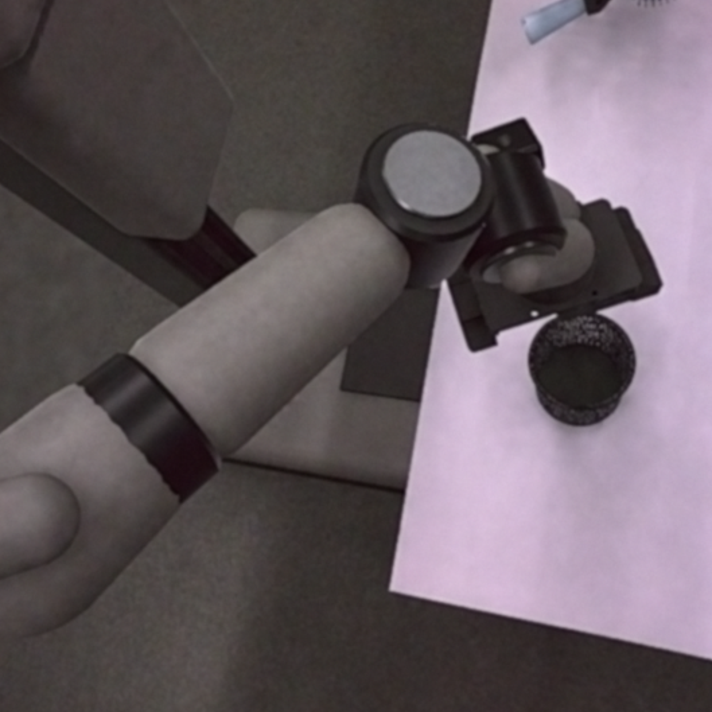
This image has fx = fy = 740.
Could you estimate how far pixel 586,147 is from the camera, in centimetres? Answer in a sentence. Pixel 586,147 sits about 80 cm away.
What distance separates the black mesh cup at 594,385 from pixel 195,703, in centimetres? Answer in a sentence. I get 103 cm.
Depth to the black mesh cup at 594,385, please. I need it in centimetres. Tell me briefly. Estimated at 73 cm.
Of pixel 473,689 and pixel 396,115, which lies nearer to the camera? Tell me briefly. Pixel 473,689, by the look of it.
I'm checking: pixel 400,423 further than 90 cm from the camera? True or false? True.
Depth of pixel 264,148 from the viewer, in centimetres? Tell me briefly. 167 cm.
